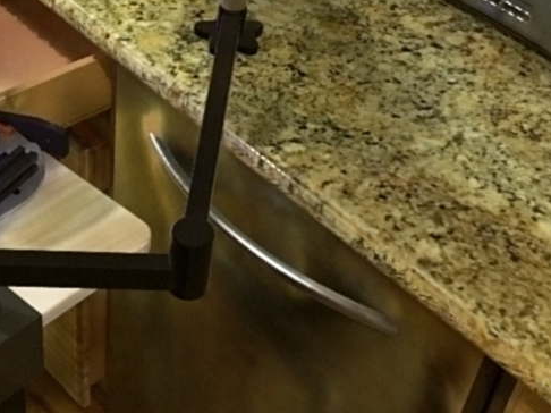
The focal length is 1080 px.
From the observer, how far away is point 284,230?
1239 mm

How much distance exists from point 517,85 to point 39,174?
601mm

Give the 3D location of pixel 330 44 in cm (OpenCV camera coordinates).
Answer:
(6.8, -20.2, 137.7)

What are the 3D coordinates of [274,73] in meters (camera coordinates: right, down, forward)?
(-0.001, -0.160, 1.318)

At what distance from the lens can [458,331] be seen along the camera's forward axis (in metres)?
1.08

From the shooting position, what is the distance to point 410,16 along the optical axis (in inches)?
57.01

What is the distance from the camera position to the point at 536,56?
141.4cm

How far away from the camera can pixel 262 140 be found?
1221 mm

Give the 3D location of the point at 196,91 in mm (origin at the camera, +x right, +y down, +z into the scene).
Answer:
(-93, -135, 1272)

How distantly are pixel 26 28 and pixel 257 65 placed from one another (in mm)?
454

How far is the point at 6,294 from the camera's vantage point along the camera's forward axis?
1.02m

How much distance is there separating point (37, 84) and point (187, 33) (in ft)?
0.66

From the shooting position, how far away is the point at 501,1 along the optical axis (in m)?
1.40

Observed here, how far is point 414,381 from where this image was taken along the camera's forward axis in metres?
1.18

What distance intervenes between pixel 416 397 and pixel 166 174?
0.43 meters

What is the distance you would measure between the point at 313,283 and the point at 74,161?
0.48 m

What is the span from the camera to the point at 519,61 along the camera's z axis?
140.0 cm
